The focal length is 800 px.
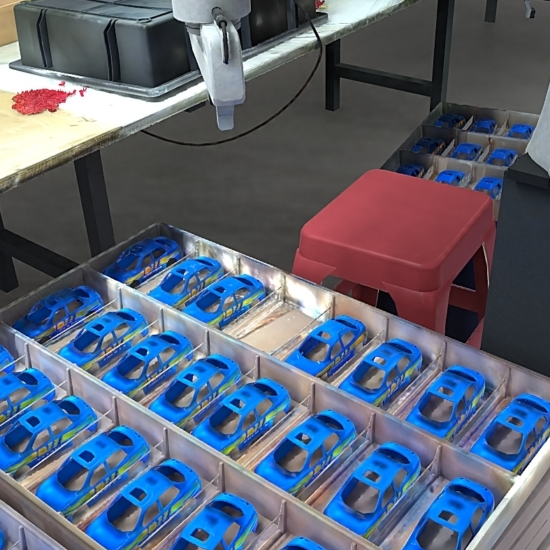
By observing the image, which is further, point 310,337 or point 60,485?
point 310,337

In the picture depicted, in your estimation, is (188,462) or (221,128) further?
(221,128)

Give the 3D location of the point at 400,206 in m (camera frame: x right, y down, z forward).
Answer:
(0.214, -0.117, 1.377)

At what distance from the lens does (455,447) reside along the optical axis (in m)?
0.791

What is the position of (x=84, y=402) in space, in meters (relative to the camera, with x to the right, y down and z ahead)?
(-0.212, 0.142, 0.885)

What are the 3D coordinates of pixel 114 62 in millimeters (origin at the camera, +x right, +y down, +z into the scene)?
(-222, -294, 1103)

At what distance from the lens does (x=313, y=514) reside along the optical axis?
0.728 metres

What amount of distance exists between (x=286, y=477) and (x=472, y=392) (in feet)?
0.844

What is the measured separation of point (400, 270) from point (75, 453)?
0.620 meters

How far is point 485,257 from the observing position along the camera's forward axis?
1426 millimetres

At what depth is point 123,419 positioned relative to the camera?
0.881 m

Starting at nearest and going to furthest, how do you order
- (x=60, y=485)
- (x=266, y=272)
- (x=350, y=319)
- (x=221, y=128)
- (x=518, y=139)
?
(x=60, y=485)
(x=221, y=128)
(x=350, y=319)
(x=266, y=272)
(x=518, y=139)

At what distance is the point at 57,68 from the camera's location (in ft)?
3.914

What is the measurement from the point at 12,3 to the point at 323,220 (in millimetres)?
634

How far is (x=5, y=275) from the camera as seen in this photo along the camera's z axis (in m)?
2.010

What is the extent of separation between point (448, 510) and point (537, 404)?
21.2cm

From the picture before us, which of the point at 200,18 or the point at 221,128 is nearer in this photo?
the point at 200,18

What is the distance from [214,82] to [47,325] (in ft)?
1.275

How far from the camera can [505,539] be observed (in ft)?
2.512

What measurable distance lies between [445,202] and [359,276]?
0.224 metres

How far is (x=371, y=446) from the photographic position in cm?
85.1

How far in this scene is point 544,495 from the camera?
2.719 ft

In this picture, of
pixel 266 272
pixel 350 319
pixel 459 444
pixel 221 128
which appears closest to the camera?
pixel 459 444
